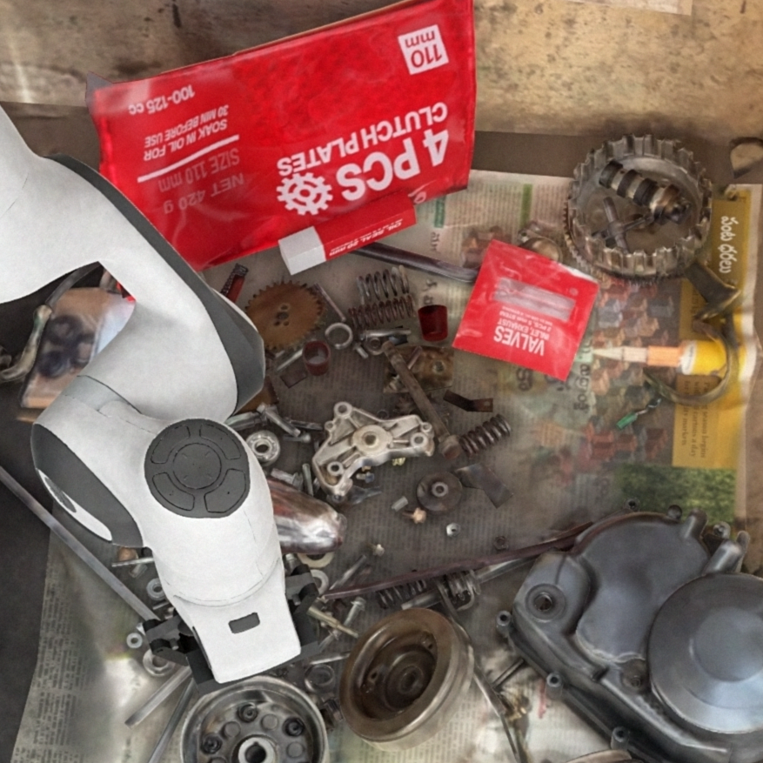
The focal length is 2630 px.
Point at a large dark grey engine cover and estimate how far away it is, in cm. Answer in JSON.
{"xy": [738, 638], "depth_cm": 197.7}
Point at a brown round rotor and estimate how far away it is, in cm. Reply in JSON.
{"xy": [426, 647], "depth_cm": 201.6}
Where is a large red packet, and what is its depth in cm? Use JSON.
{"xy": [288, 143], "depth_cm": 209.5}
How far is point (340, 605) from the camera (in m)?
2.074
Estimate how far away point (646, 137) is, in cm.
221.3
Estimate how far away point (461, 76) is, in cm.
213.8
